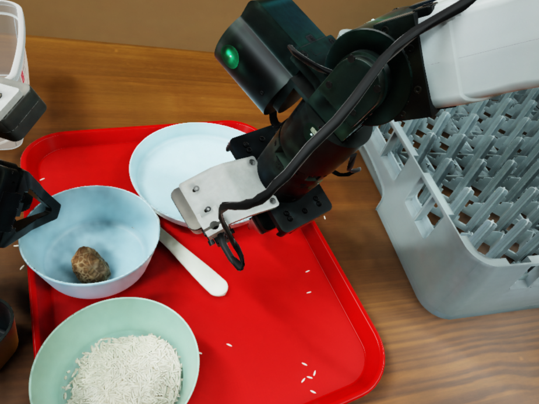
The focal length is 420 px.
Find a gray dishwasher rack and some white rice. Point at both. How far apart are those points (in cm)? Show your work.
Gray dishwasher rack: at (434, 251), depth: about 46.7 cm
White rice: at (131, 364), depth: about 35.1 cm
Offset across the image: about 30.7 cm
Depth offset = 46.7 - 35.1 = 11.6 cm
Total distance = sqrt(offset across the image^2 + depth offset^2) = sqrt(30.7^2 + 11.6^2) = 32.8 cm
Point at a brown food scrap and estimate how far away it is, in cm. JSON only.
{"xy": [92, 265], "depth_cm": 39.2}
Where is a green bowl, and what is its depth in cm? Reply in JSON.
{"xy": [56, 362], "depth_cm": 33.1}
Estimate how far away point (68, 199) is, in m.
0.418
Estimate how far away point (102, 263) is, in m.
0.400
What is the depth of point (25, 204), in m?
0.403
